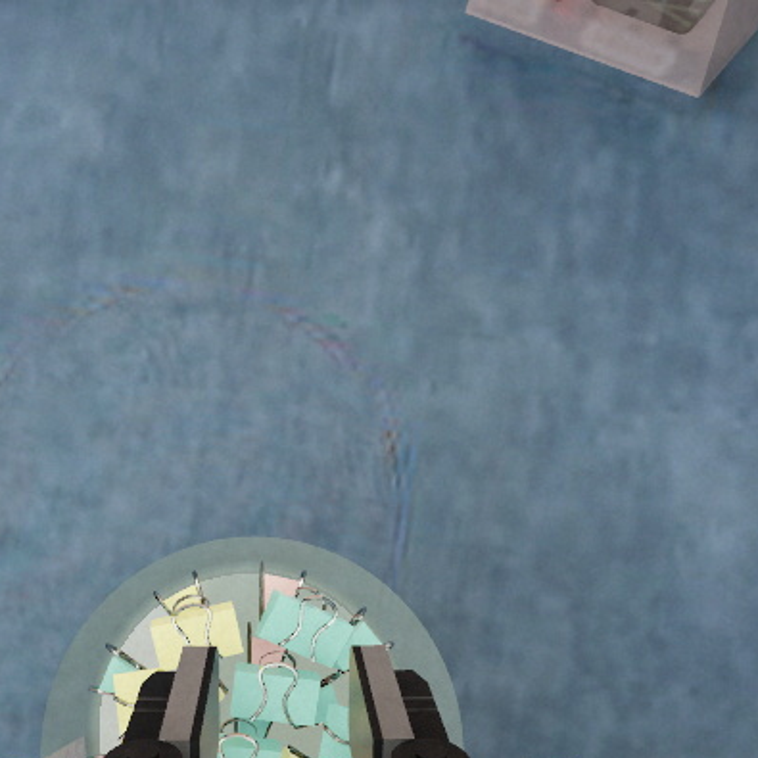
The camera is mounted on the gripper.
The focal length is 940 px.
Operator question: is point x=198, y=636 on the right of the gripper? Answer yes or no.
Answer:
no
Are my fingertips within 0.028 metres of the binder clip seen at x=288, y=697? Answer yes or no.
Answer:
no
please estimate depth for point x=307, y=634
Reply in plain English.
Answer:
It's roughly 0.234 metres from the lens.
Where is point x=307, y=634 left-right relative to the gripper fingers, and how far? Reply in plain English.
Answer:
Something like 0.007 metres to the right.
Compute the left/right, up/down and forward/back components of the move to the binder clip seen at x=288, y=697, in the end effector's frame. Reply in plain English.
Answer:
Go 0.002 metres to the right, 0.023 metres down and 0.045 metres forward.
